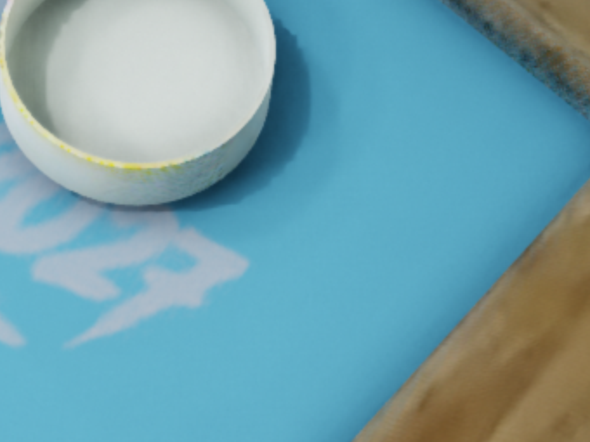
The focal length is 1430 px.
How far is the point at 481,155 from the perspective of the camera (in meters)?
0.32

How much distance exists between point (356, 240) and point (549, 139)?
0.05 m

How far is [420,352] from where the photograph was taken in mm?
297

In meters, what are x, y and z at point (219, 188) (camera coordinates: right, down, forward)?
(-0.016, -0.007, 0.306)

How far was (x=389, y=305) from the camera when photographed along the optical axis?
0.986 feet

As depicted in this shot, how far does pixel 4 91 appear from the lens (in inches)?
11.54

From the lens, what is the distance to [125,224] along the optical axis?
30.0cm

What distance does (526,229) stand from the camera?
311 millimetres

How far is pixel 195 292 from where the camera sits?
296mm

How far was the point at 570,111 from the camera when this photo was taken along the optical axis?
0.32 meters

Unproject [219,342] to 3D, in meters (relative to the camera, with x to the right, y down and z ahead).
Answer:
(-0.015, 0.025, 0.293)

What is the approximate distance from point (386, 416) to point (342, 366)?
23 mm

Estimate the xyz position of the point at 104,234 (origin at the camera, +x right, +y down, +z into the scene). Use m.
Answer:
(-0.040, 0.003, 0.299)

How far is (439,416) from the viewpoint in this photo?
27.5 cm
